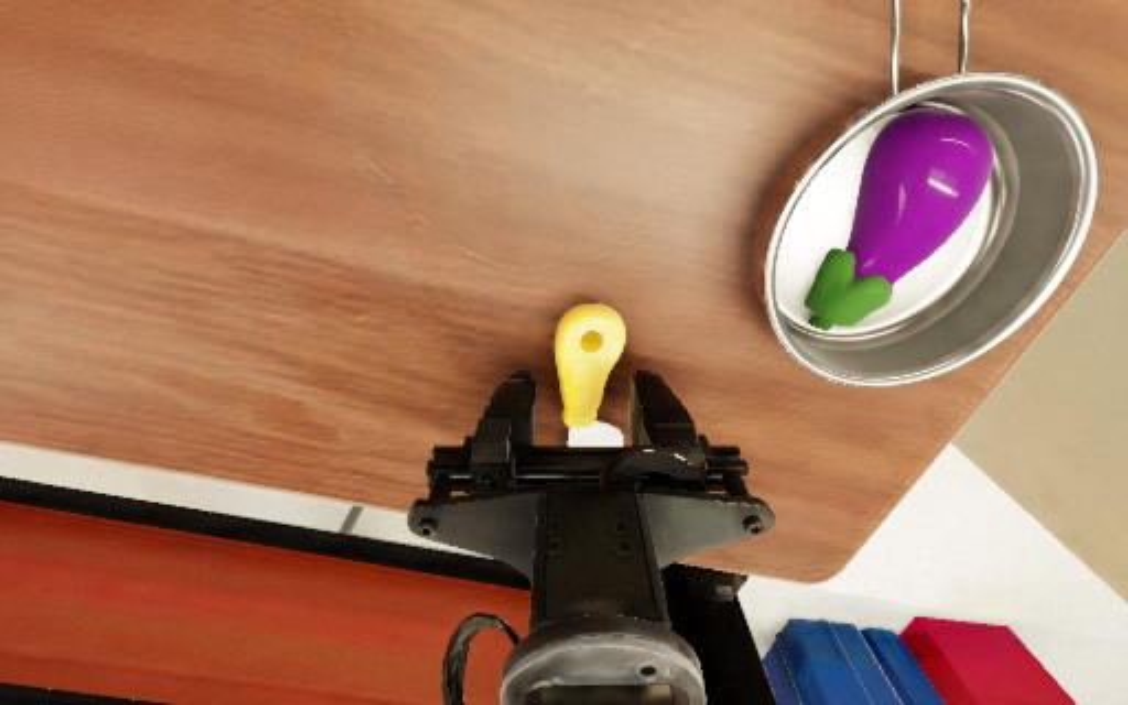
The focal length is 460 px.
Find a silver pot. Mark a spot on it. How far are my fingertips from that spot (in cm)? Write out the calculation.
Where the fingertips would meet: at (582, 394), depth ≈ 18.4 cm
Silver pot: at (983, 261), depth ≈ 16.9 cm
Forward = object depth − fingertip depth = 16.9 − 18.4 = -1.5 cm
Right of the fingertips ≈ 14.7 cm
Down from the fingertips ≈ -5.1 cm
Total distance = √(forward² + right² + down²) = √((-1.5)² + 14.7² + (-5.1)²) = 15.6 cm
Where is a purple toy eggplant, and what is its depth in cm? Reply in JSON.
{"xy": [948, 157], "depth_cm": 13.6}
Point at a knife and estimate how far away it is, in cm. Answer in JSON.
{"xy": [582, 366], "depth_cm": 17.1}
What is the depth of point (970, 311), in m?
0.167
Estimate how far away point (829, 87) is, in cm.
14.6
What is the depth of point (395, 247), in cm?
16.9
